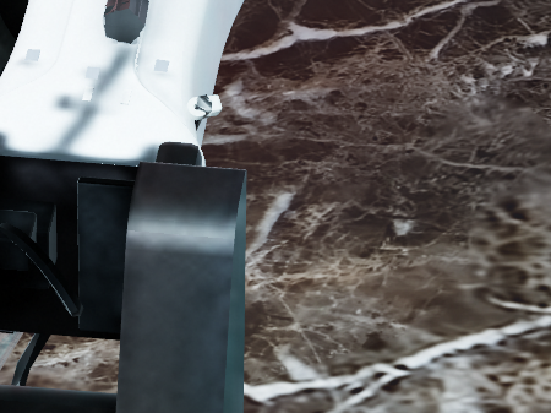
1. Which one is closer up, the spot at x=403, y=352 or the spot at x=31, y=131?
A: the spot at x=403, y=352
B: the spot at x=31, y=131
B
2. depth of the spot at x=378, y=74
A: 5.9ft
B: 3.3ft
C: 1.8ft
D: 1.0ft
A
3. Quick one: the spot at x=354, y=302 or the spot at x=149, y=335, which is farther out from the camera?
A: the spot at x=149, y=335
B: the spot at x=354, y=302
B
